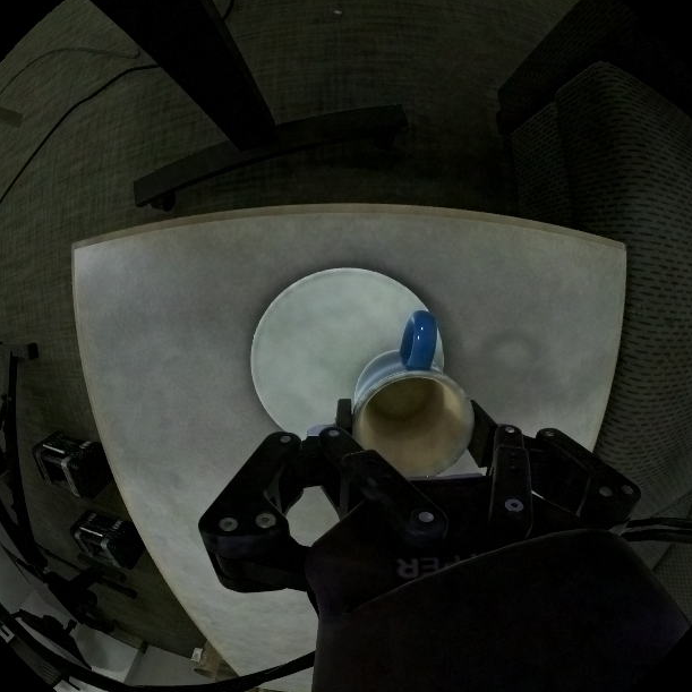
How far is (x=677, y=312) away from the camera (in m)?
0.221

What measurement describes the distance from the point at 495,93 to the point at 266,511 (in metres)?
0.924

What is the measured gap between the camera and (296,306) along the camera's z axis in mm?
212

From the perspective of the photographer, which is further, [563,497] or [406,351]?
[406,351]

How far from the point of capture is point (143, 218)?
61.3 cm

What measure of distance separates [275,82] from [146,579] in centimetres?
197.0

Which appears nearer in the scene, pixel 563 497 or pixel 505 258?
pixel 563 497

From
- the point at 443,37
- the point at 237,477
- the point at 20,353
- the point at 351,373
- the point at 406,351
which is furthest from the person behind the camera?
the point at 20,353

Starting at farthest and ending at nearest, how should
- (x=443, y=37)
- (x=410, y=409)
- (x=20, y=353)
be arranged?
(x=20, y=353)
(x=443, y=37)
(x=410, y=409)

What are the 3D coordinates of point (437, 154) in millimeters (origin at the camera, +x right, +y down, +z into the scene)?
(209, -434, 582)

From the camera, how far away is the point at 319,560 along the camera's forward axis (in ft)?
0.194

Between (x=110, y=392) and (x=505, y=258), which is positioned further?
(x=110, y=392)

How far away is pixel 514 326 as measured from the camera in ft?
0.738

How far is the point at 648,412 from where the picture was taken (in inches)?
10.20

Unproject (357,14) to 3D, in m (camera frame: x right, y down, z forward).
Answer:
(0.035, -0.895, 0.478)

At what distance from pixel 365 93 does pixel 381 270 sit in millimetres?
630

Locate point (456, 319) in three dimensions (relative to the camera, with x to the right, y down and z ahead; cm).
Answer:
(8.5, -2.0, 22.4)

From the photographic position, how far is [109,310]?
224 millimetres

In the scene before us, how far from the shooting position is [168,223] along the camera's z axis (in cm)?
20.8

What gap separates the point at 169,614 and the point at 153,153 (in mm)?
2097

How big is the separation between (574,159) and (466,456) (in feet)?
1.470

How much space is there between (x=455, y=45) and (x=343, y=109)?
0.396 metres

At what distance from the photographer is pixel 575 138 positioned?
0.948ft
